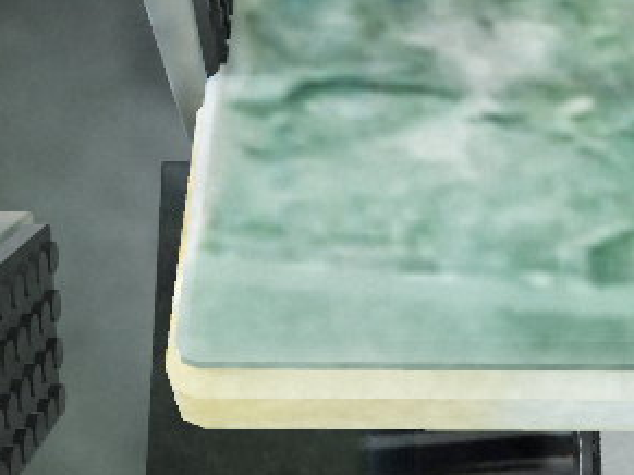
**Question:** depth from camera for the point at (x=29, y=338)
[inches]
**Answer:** 4.9 in

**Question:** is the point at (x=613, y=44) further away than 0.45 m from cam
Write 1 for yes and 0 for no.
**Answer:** 0

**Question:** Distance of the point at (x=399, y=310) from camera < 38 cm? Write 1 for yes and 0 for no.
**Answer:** 1

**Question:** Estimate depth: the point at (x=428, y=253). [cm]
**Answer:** 17.6 cm

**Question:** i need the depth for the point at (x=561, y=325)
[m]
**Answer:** 0.169 m

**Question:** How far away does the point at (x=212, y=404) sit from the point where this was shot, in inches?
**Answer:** 7.0 in

